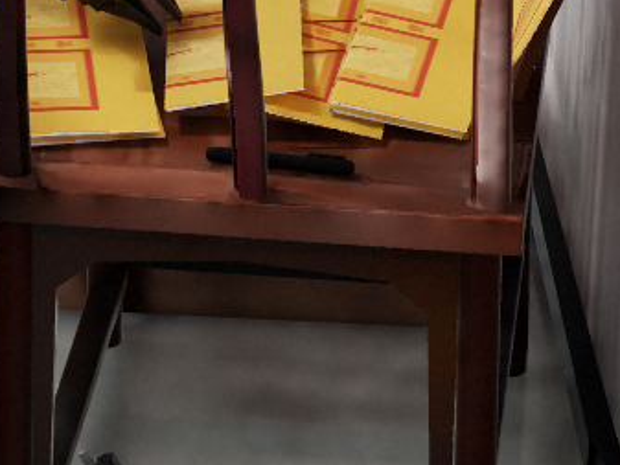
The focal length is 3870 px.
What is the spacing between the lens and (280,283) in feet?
12.733

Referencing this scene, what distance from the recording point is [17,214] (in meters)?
3.186

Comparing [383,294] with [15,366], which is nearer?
[15,366]

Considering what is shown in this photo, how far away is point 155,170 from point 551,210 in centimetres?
90.1

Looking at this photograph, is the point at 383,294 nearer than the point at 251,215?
No

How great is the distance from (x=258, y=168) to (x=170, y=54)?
0.239 m

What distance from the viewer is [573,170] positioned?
153.57 inches

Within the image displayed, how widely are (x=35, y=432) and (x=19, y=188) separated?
0.251 meters

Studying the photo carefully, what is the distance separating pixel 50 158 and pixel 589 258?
2.491ft

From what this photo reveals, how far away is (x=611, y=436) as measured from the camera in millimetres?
3632

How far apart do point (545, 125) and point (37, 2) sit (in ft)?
2.712

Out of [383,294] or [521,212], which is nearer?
[521,212]

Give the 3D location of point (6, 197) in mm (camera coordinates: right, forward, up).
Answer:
(-249, 3180, 29)

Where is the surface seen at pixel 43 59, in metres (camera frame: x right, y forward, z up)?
(-0.231, 3.349, 0.150)

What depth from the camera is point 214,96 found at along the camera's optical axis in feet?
10.698

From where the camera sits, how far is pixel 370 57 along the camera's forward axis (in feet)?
10.961

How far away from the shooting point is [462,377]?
10.596 feet

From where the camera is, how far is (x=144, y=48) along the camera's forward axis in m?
3.373

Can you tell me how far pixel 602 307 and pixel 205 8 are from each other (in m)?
0.542

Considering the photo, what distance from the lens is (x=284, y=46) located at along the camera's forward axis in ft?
10.920

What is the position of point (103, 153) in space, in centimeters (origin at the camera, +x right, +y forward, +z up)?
(-17.2, 322.8, 6.6)
